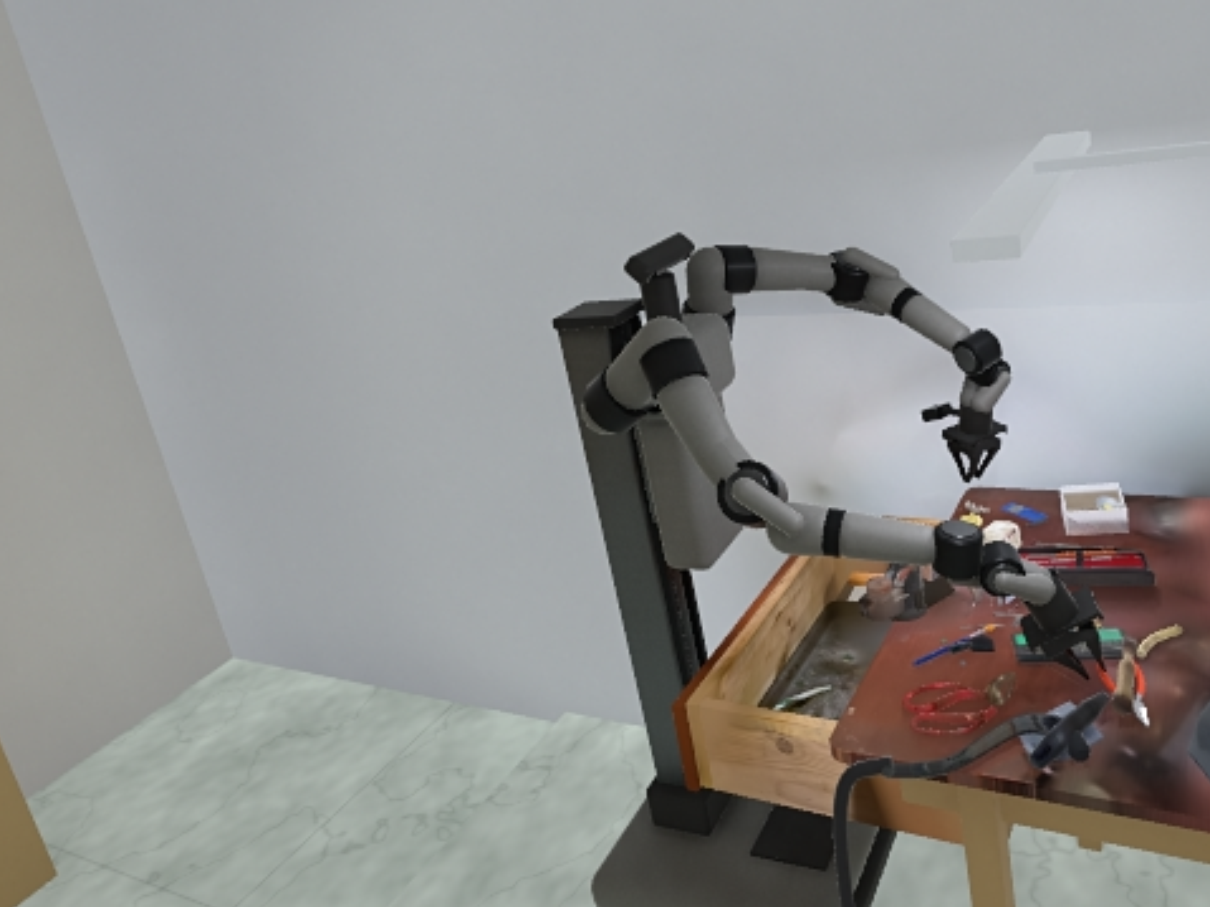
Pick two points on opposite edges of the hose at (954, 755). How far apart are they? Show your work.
Real span: about 21.6 cm
Edges: (896, 778), (1057, 715)
Span in pixels = sqrt((1057 - 896)^2 + (778 - 715)^2) = 173 px
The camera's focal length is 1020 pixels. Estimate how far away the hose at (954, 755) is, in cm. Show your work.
Depth = focal length * real span / span in pixels = 1020 * 21.6 / 173 = 127.4 cm
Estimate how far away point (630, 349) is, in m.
1.512
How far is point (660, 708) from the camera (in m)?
1.922
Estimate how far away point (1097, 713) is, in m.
1.258
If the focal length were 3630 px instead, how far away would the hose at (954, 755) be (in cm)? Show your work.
Depth = focal length * real span / span in pixels = 3630 * 21.6 / 173 = 453.2 cm
